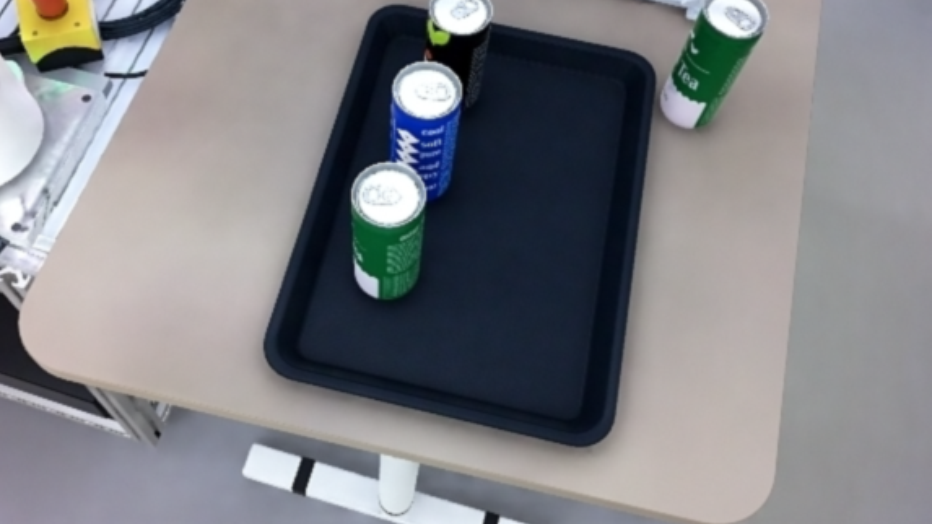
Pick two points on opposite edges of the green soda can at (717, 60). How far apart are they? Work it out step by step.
Real size ~ 5.2 cm
Opposite edges: (685, 43), (740, 73)
Apparent size = sqrt((740 - 685)**2 + (73 - 43)**2) = 63 px
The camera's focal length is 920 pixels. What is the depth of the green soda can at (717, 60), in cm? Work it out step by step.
Distance from the camera = focal length * real size / apparent size = 920 * 5.2 / 63 = 75.9 cm
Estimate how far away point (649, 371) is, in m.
0.733
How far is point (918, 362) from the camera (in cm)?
170.1
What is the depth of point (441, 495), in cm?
155.4
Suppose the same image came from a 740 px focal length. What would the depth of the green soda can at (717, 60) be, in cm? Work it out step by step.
Distance from the camera = focal length * real size / apparent size = 740 * 5.2 / 63 = 61.1 cm
